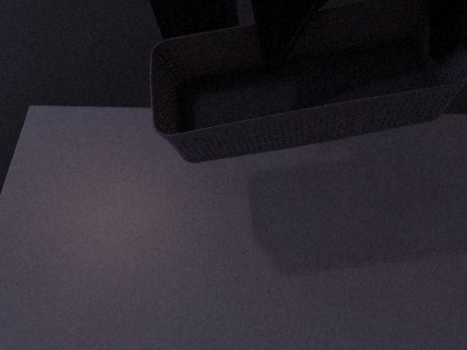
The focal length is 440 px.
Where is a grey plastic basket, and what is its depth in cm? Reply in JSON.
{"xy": [244, 103], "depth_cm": 40.4}
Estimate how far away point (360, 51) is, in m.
0.41
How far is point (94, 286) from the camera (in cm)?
47.0
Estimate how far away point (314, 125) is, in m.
0.35
